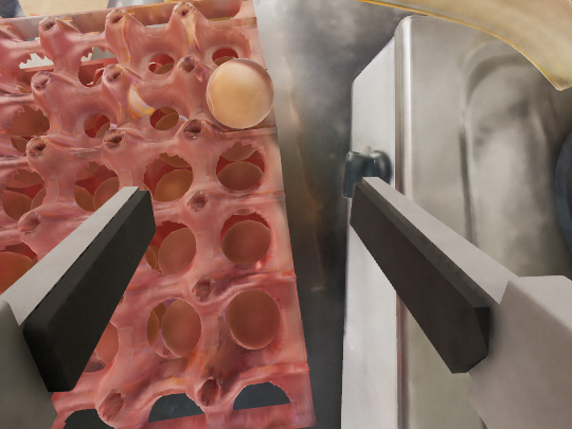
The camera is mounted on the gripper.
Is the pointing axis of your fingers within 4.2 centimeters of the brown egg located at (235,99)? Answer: Yes.
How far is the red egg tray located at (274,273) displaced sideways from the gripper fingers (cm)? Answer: Right by 1.6 centimeters.
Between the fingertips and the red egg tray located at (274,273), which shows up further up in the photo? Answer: The fingertips.
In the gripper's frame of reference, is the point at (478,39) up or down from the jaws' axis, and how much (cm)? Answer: Up by 5.5 centimeters.
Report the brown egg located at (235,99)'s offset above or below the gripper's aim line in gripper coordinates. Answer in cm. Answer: Up by 1.7 centimeters.
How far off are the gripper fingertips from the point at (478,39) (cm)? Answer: 28.0 centimeters.
